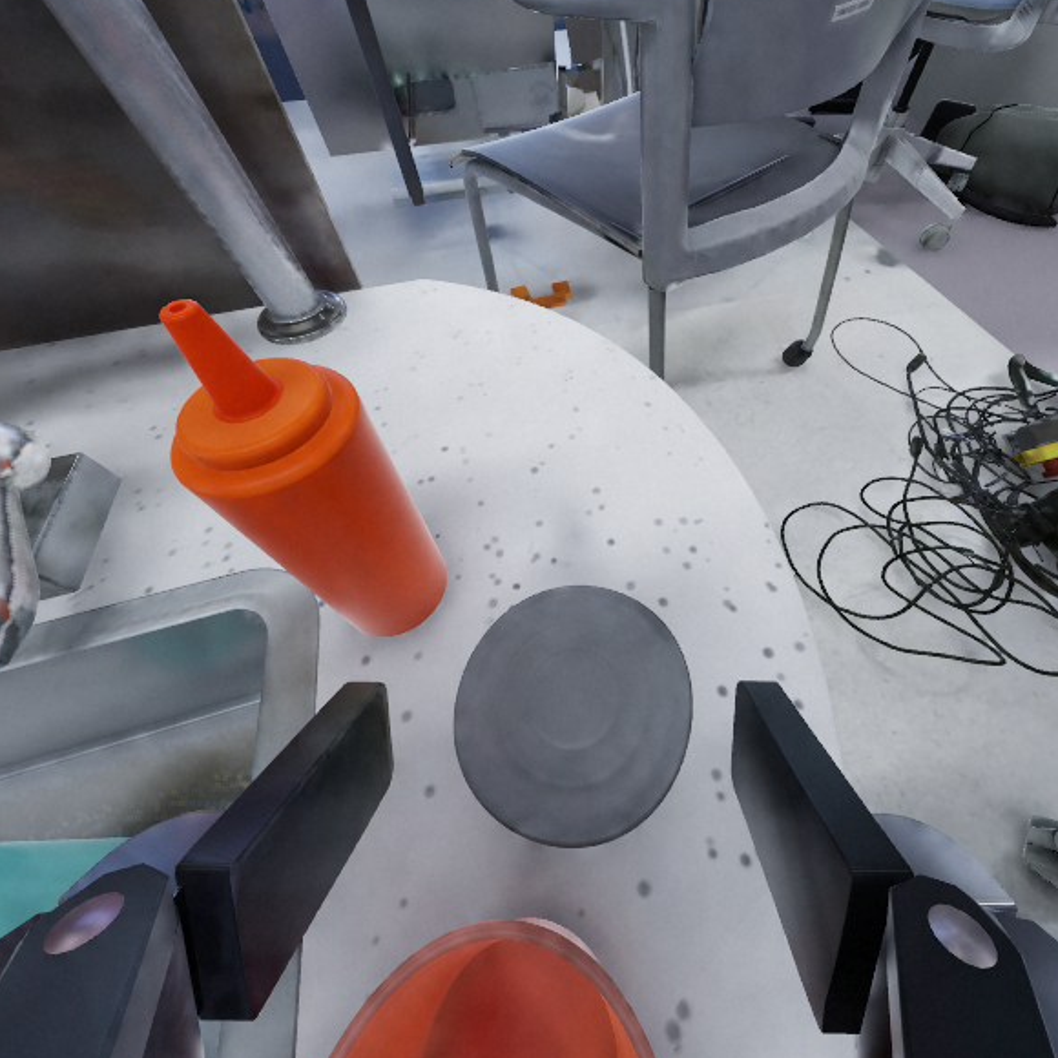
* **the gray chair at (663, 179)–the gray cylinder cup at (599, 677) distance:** 489 millimetres
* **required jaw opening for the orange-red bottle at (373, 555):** 36 millimetres
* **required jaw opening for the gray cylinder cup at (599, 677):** 41 millimetres
